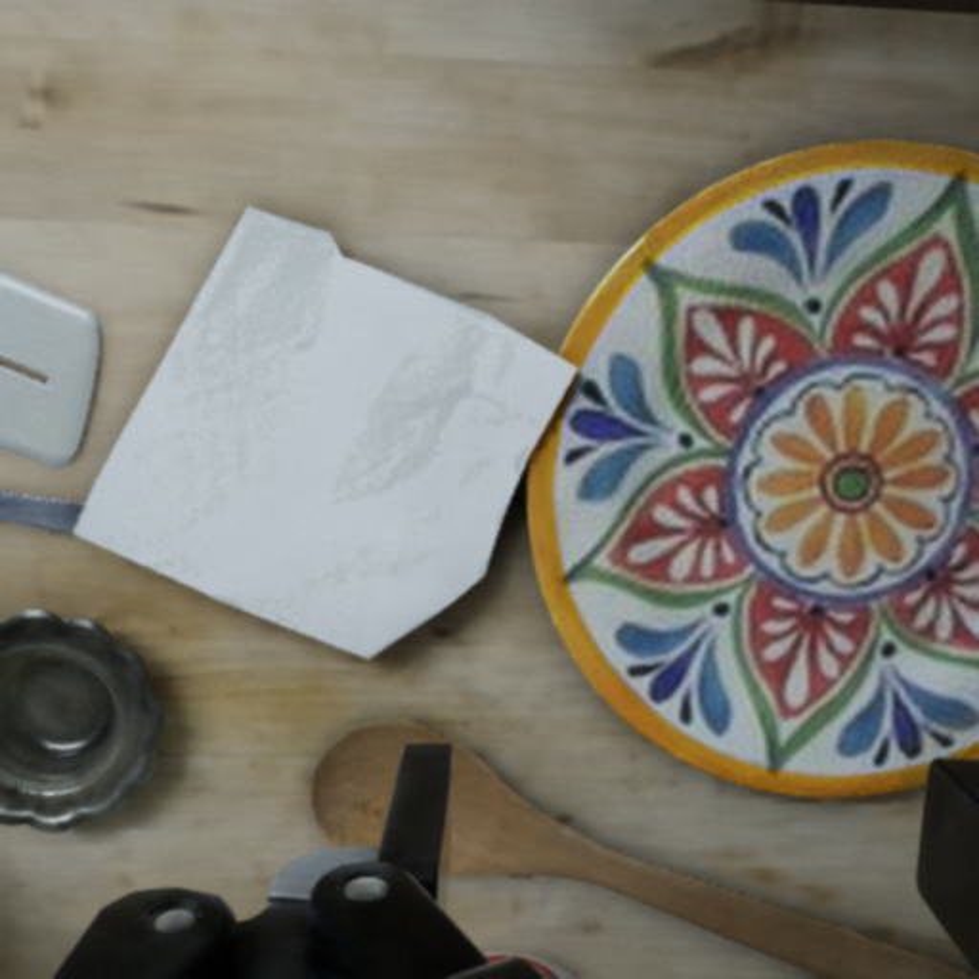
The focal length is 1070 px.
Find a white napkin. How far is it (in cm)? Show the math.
Position in the image: (339, 413)
Edge pixels: (161, 363), (497, 531)
Span in the image = sqrt((497 - 161)^2 + (531 - 363)^2) = 376 px
Actual span ≈ 14.5 cm
Depth = focal length * actual span / span in the image = 1070 * 14.5 / 376 = 41.3 cm
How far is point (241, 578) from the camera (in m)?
0.414
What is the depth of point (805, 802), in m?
0.473
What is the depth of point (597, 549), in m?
0.430
